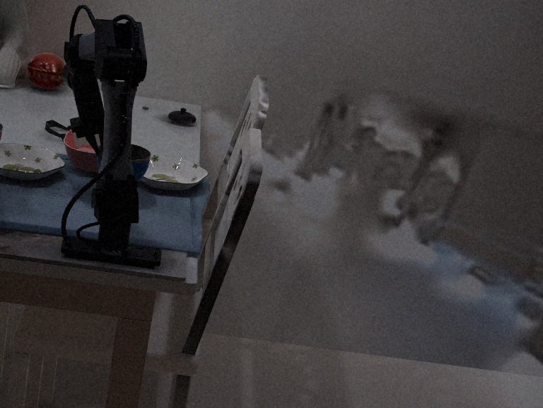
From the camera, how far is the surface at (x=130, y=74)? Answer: Around 8.5 ft.
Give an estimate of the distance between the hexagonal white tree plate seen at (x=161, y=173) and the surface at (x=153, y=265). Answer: About 1.8 ft apart.
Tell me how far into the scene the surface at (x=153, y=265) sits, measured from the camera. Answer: 8.6 ft.
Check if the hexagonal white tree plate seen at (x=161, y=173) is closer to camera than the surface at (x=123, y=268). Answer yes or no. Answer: no
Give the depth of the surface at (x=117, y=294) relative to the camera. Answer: Roughly 8.7 ft.
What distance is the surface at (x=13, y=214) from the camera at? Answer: About 9.1 ft from the camera.
